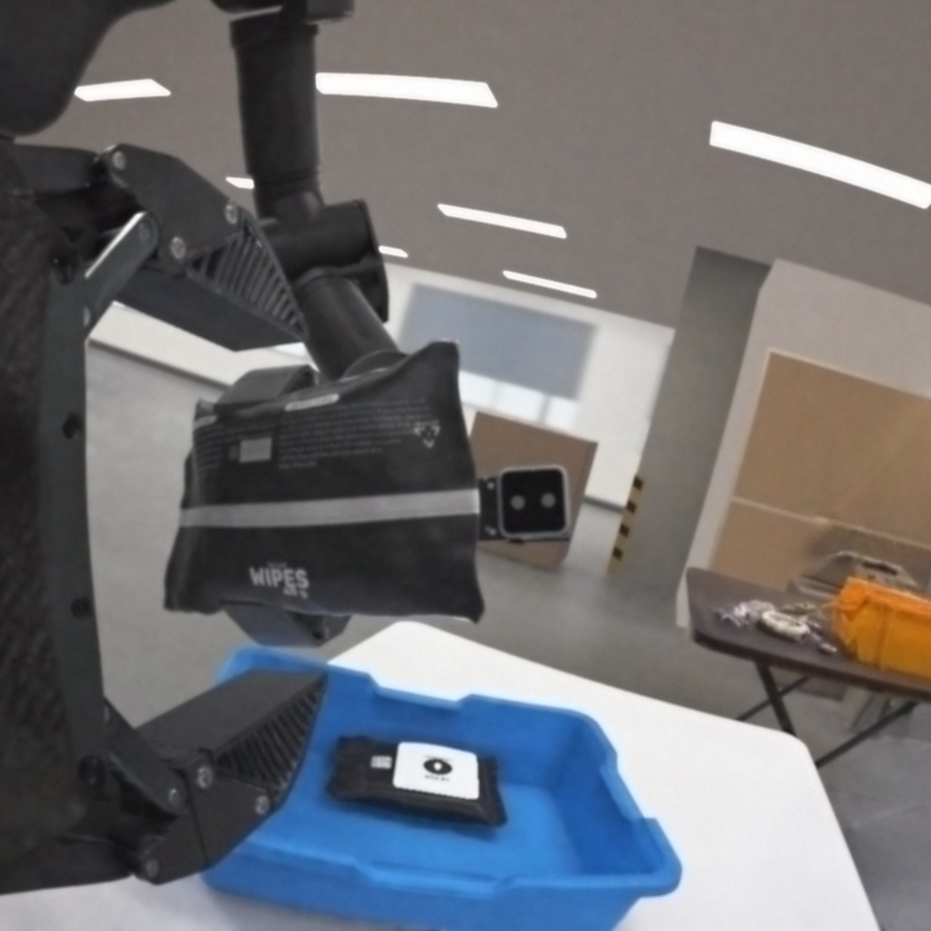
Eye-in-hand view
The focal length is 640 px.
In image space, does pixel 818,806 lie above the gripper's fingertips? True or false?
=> False.
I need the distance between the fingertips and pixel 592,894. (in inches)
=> 11.2 inches.
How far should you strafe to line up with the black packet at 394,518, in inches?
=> Right 1.1 inches.
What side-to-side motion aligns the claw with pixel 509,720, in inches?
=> Right 0.5 inches.
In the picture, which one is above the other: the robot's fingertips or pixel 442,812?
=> The robot's fingertips.
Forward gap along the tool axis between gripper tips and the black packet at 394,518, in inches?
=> 0.2 inches.
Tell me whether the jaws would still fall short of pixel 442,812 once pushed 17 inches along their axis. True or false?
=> False.
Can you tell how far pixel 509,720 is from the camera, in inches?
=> 20.4 inches.
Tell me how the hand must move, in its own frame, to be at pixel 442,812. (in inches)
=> Left 1.0 inches, down 9.5 inches and forward 9.8 inches.
